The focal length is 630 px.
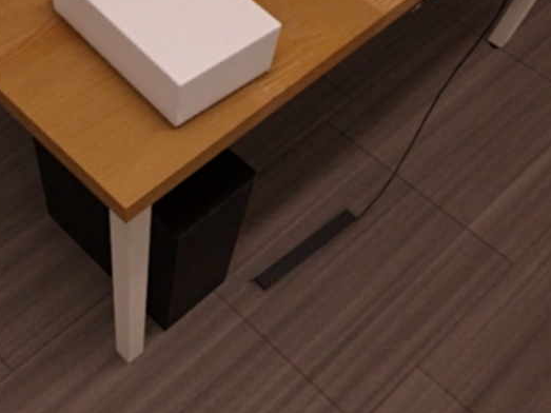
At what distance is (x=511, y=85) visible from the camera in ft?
6.74

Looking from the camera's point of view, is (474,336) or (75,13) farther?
(474,336)

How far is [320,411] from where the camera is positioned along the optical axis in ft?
4.55

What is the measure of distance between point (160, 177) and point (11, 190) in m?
0.96

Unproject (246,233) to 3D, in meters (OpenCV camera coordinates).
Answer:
(-0.078, 0.069, 1.604)

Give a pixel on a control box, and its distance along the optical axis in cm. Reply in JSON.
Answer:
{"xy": [211, 42], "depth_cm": 77.1}

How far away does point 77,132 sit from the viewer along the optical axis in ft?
2.49

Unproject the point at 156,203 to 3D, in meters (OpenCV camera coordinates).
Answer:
(-0.206, -0.005, 1.079)

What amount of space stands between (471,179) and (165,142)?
123.0cm

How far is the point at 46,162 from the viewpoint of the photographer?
1.29 metres

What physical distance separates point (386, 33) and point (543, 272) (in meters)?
0.84

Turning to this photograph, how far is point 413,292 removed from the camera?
1.60 meters

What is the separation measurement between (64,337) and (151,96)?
778 millimetres

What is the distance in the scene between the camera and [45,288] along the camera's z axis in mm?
1408

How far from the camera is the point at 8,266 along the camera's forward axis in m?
1.42

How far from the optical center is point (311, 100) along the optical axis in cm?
188.9
